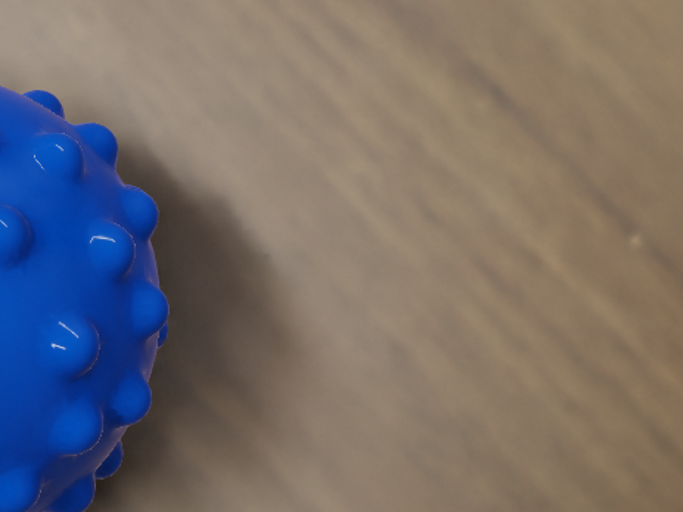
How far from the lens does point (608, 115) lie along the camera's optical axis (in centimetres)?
22.9

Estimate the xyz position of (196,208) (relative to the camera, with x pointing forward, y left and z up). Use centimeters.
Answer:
(22.5, 2.1, 0.7)

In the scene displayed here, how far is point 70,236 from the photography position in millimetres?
175

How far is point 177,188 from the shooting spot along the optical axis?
225 mm

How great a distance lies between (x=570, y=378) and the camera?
0.225 m

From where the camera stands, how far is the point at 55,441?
0.176 m

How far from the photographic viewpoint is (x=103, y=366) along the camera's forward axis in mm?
179

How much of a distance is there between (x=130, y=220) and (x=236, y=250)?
40 mm

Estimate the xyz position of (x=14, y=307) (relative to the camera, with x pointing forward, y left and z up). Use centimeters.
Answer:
(16.9, 3.5, -0.6)

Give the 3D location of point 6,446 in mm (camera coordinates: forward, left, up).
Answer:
(173, 37, -21)

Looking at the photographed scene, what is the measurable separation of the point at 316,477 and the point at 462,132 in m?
0.054

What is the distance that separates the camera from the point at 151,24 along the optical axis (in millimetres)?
228

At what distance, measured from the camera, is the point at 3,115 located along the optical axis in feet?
0.591

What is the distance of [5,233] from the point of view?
167mm
